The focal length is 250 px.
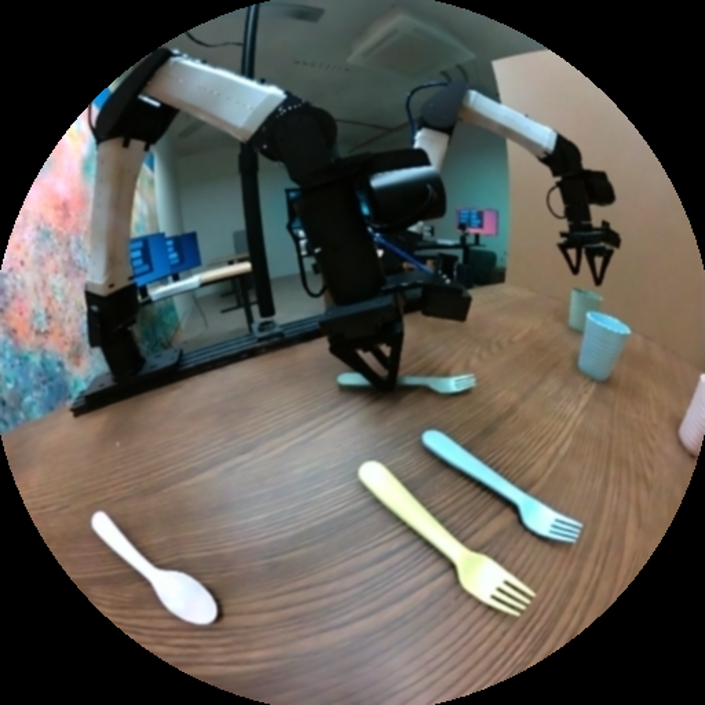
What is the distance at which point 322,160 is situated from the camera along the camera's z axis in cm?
14.7

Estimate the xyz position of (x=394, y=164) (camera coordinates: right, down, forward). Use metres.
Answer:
(0.035, -0.156, 0.164)

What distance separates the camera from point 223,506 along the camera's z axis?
0.152m

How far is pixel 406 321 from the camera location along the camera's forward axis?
17.99 inches

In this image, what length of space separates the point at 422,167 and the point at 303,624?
334 millimetres

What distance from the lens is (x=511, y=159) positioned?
20.82 inches

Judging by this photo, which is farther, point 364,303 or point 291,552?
point 364,303

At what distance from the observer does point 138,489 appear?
5.85 inches

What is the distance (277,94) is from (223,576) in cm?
35.9

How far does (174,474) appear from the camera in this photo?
173 mm

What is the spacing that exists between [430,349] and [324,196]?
26.1 cm

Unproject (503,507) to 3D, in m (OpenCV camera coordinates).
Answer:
(0.112, 0.115, 0.136)

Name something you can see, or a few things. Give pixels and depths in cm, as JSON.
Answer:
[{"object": "white spoon", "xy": [190, 583], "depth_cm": 8.7}, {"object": "yellow fork", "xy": [478, 576], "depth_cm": 9.4}, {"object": "cup", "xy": [603, 331], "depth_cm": 20.7}]

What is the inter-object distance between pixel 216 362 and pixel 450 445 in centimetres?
33.5

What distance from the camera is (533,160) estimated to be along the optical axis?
466 millimetres

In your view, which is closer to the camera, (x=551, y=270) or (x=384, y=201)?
(x=384, y=201)

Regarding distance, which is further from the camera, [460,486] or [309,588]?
[460,486]

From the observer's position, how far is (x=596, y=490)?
0.115 metres
